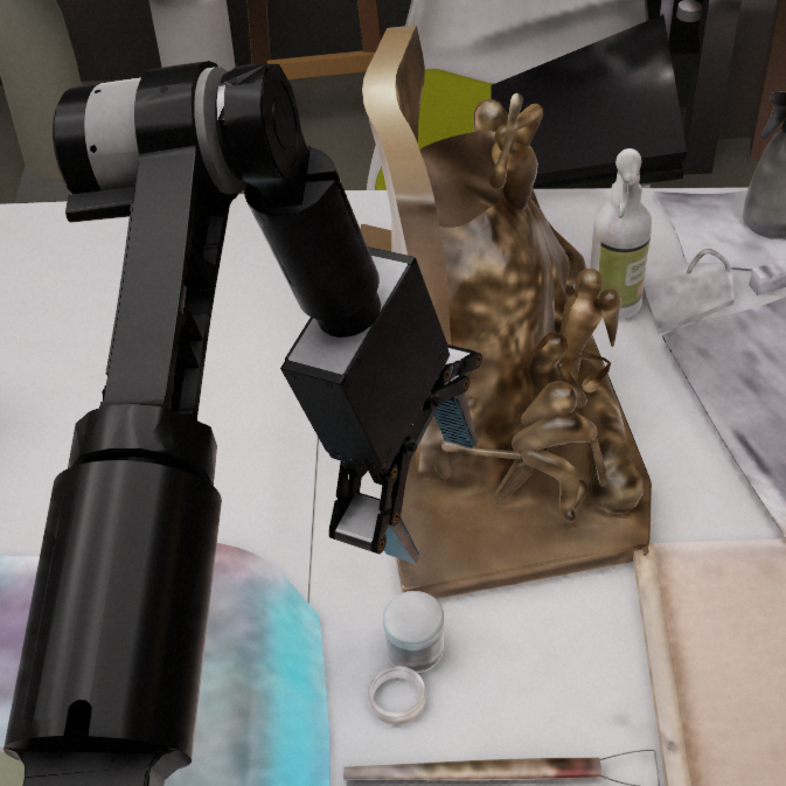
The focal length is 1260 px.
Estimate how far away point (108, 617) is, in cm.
45.2
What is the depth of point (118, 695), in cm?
44.0
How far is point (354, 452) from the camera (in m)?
0.739
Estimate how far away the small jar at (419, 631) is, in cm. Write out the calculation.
True span ~ 5.5 cm
Endpoints: (384, 631), (443, 631)
Apparent span = 443 - 384 = 59 px
Distance = focal length * true span / apparent span = 1260 * 5.5 / 59 = 117.5 cm
